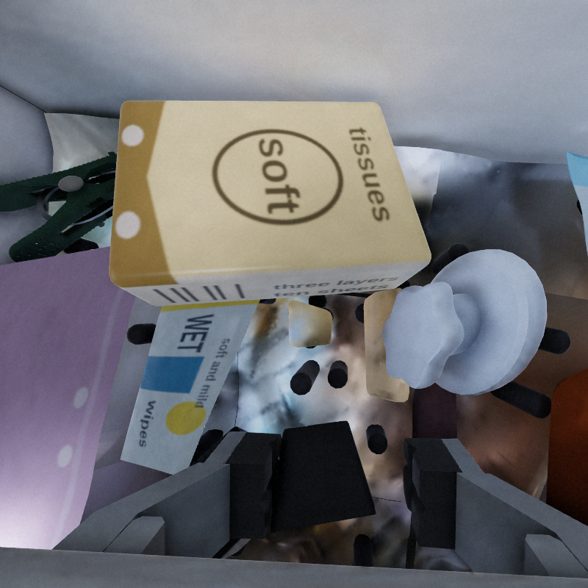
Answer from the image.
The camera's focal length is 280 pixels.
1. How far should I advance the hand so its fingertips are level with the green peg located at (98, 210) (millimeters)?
10 mm.
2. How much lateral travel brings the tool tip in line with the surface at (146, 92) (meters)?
0.064 m left.
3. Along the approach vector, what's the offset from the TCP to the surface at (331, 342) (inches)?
1.2 in.
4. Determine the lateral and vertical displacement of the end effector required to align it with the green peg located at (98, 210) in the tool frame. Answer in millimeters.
83 mm left and 77 mm up.
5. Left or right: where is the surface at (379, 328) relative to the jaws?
Right.
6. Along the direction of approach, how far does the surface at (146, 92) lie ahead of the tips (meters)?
0.008 m.
